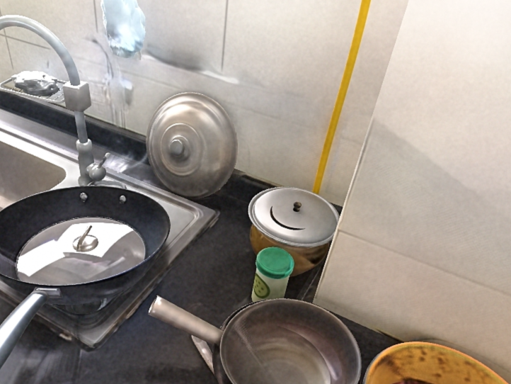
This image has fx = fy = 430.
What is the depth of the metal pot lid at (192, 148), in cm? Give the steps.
Actual span ≈ 23.3 cm
Edges: (175, 95), (208, 195)
Span in the image = √((208 - 175)² + (195 - 95)²) = 105 px
Distance = focal length × actual span / span in the image = 430 × 23.3 / 105 = 95.4 cm
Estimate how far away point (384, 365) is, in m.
0.590
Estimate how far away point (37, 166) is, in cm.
112.1
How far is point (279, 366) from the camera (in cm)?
65.8
